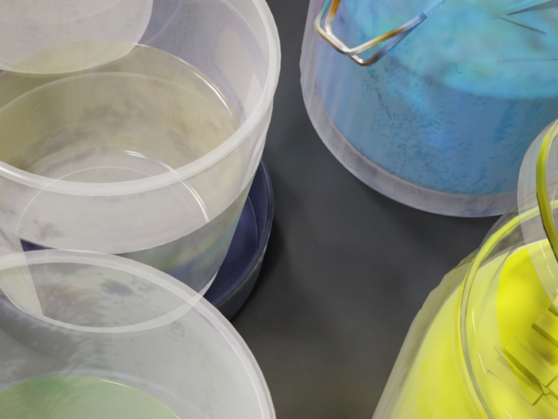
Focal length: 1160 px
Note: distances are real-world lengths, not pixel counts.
Query: Based on this photo, what's the distance between pixel (205, 263) and pixel (243, 220)?
Result: 6.0 centimetres
Query: Figure out whether pixel (150, 258) or pixel (375, 381) is nearer the camera.
Result: pixel (150, 258)
Query: What's the distance to pixel (243, 220) from the camera position?
Result: 41.0 centimetres
Query: Compute the depth of pixel (278, 97) in camera coordinates.
Result: 44.7 centimetres
Query: I'd like the distance from the camera to pixel (205, 263).
Result: 35.2 centimetres
Query: Find the depth of pixel (207, 279).
Result: 36.9 centimetres
